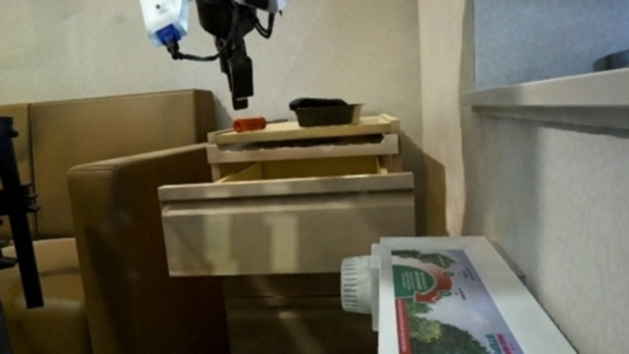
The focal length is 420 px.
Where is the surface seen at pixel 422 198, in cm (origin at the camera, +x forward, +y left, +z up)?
(136.4, -35.3, -6.9)

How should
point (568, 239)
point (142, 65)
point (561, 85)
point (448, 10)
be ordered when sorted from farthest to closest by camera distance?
point (142, 65)
point (448, 10)
point (568, 239)
point (561, 85)

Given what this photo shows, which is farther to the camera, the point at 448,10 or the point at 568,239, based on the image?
the point at 448,10

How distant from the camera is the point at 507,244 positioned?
42.8 cm

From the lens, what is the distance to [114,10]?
1.422 meters

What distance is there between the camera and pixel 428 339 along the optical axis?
28.0cm

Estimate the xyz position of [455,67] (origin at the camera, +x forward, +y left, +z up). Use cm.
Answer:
(67.9, -23.0, 17.9)

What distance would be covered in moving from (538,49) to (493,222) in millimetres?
232

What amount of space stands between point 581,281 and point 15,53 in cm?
184.1

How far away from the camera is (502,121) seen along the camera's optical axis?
1.392ft

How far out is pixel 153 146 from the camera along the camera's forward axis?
129.1 cm

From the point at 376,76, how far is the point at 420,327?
1.118 meters

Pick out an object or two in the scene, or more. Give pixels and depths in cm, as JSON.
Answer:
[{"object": "orange screwdriver", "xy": [248, 123], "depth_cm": 89.7}, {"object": "black plastic tray", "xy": [309, 115], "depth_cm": 87.4}]

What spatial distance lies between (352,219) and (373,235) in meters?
0.039

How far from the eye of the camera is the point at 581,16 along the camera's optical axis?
1.684 ft

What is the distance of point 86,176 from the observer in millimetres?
723

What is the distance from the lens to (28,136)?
138.4cm

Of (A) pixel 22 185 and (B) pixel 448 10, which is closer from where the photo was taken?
(A) pixel 22 185
